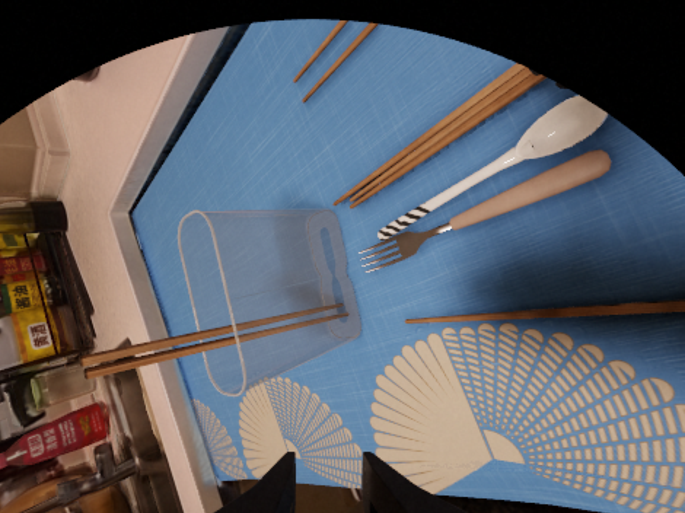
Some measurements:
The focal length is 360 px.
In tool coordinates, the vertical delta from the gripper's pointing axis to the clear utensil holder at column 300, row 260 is 4.6 centimeters up.
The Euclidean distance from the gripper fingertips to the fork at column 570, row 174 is 22.3 centimeters.
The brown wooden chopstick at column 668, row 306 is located 21.7 centimeters from the end effector's fingertips.
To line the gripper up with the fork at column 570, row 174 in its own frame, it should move 15.2 centimeters right and 10.8 centimeters up.
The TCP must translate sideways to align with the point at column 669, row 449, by 20.8 centimeters right.
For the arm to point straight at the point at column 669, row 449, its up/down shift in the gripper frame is 5.6 centimeters down.
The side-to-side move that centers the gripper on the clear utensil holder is 1.5 centimeters left.
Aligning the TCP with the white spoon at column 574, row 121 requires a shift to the right.
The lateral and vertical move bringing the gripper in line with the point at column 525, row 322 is 14.8 centimeters right and 0.8 centimeters up.
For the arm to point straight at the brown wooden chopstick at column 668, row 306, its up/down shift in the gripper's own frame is 3.2 centimeters up.
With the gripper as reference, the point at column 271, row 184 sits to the left.
